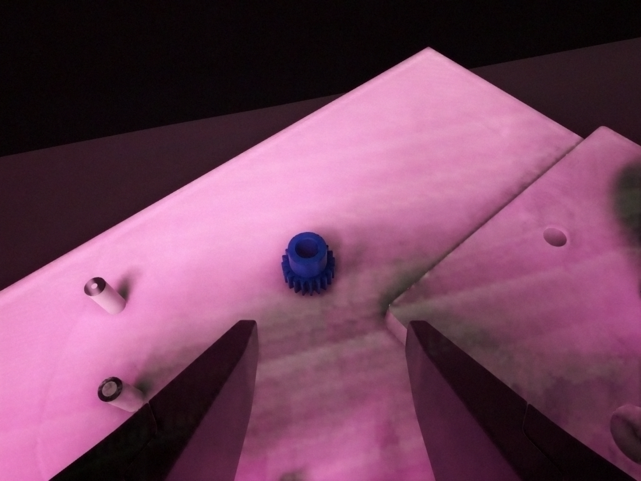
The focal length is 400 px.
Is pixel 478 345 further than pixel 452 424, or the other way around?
pixel 478 345

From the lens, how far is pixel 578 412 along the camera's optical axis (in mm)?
129

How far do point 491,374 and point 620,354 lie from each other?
0.317 ft

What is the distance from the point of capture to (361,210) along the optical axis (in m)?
0.189

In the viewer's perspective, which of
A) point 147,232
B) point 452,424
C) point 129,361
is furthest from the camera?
point 147,232

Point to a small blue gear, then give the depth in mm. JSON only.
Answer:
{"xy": [306, 270], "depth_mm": 154}

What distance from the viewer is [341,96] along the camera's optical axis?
23.2 cm

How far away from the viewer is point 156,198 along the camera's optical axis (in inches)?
7.98

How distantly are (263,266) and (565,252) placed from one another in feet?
0.403

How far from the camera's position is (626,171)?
18.2cm

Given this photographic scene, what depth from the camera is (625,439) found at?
0.136 m

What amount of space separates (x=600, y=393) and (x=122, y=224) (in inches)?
7.86

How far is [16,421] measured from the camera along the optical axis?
0.465ft

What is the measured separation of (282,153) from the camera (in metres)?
0.209

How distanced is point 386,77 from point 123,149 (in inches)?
6.14

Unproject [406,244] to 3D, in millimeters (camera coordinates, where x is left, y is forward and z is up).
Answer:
(-38, 179, -2)

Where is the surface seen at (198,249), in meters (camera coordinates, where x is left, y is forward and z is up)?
(0.054, 0.179, -0.004)

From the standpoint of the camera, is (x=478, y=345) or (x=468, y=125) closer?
(x=478, y=345)
